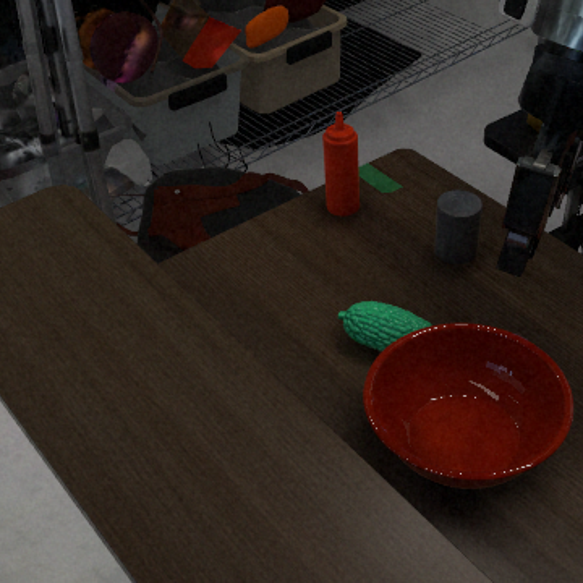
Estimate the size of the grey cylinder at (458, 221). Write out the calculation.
Real size ≈ 7.1 cm
Opposite edges: (456, 263), (460, 191)
Size in pixels = √((460 - 456)² + (263 - 191)²) = 72 px
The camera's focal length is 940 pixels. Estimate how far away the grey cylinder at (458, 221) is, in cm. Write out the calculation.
Distance = focal length × real size / size in pixels = 940 × 7.1 / 72 = 92.7 cm
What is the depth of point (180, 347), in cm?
65.7
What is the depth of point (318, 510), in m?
0.554
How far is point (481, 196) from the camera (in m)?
1.006
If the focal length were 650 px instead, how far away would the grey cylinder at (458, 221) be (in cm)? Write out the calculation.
Distance = focal length × real size / size in pixels = 650 × 7.1 / 72 = 64.1 cm
